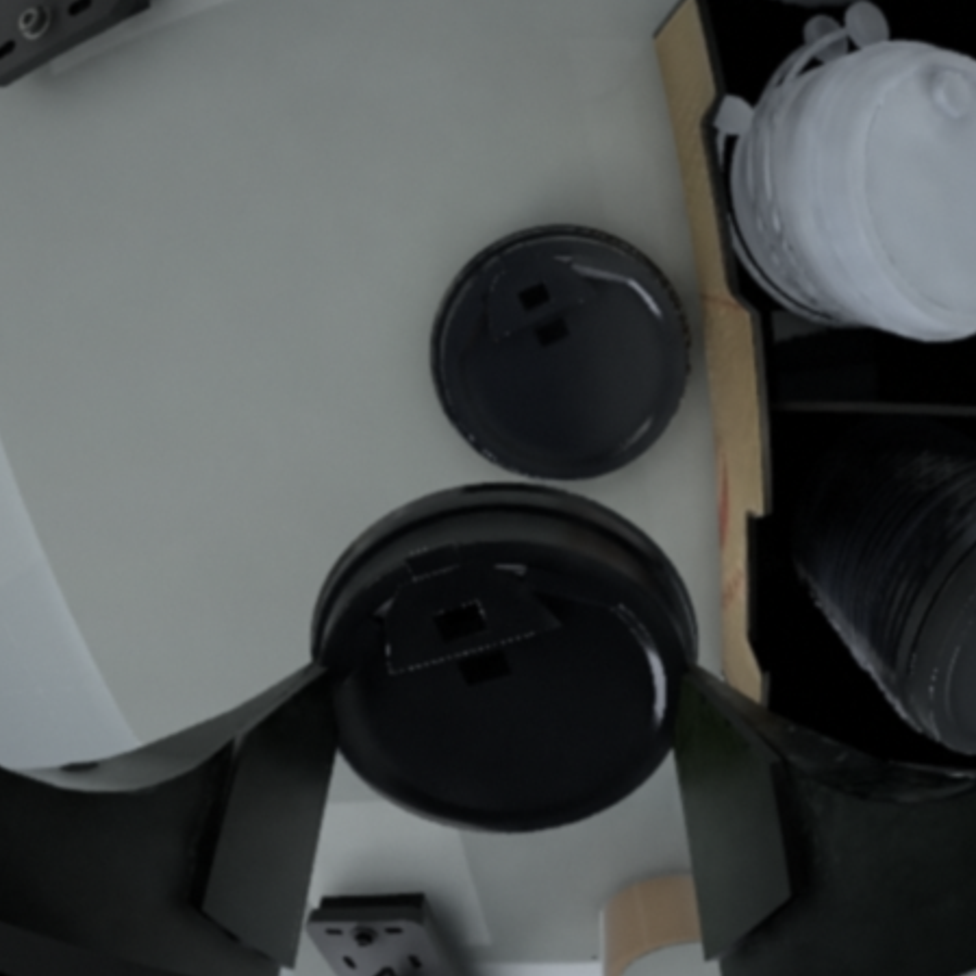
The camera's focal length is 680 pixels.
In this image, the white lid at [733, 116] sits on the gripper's right.
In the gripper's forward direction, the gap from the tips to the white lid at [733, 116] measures 14 centimetres.
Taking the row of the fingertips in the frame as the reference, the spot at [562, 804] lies below it.
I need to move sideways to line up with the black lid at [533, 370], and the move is 1 centimetre right.
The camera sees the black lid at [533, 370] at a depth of 21 centimetres.
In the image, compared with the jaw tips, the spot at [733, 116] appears higher.
